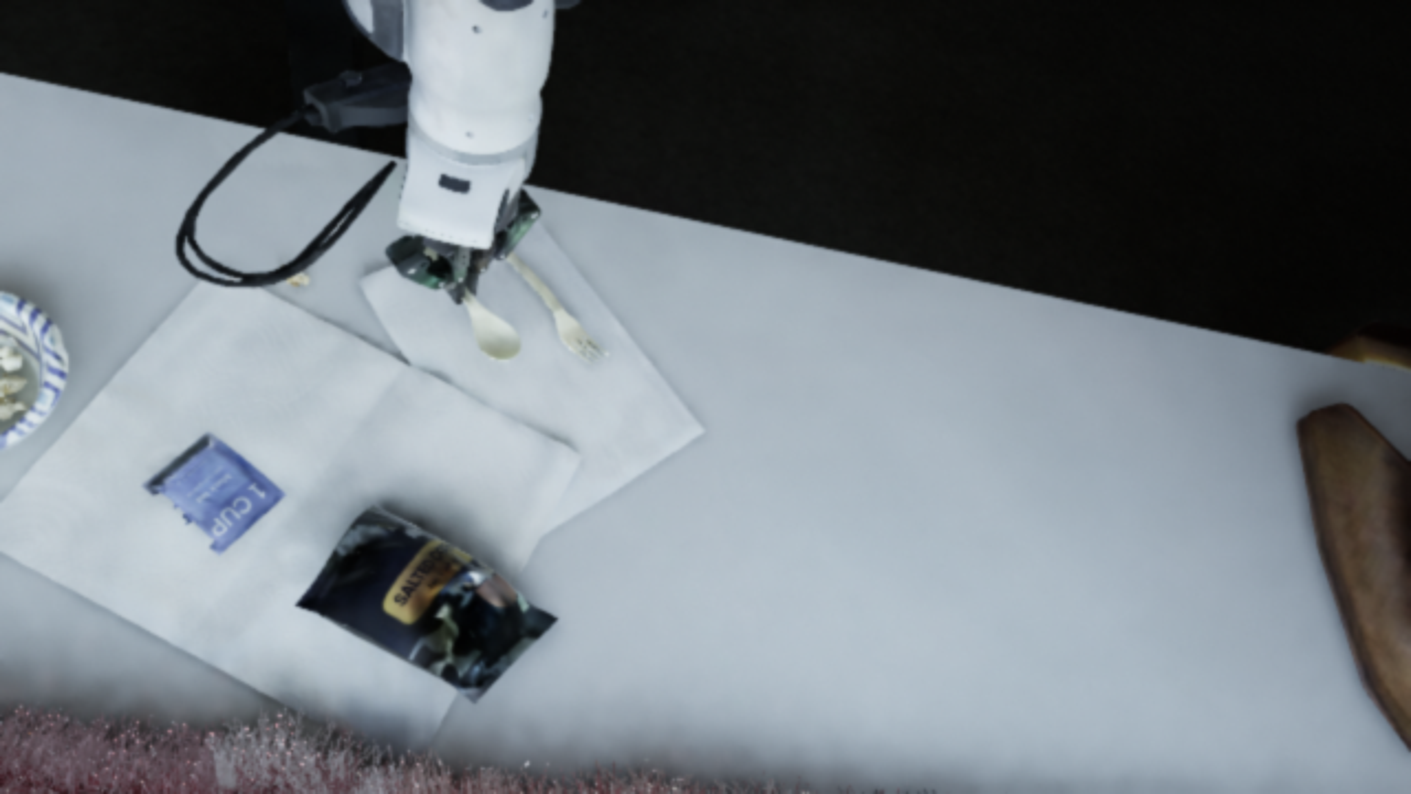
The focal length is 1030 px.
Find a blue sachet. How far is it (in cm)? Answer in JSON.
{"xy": [223, 490], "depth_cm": 79.4}
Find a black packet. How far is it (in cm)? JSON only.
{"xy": [406, 567], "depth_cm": 75.1}
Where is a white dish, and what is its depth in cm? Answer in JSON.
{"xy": [27, 334], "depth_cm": 79.4}
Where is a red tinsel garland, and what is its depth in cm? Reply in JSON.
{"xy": [274, 770], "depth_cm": 69.8}
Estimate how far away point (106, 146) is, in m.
0.910
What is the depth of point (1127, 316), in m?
1.156
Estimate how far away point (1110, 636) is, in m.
0.961
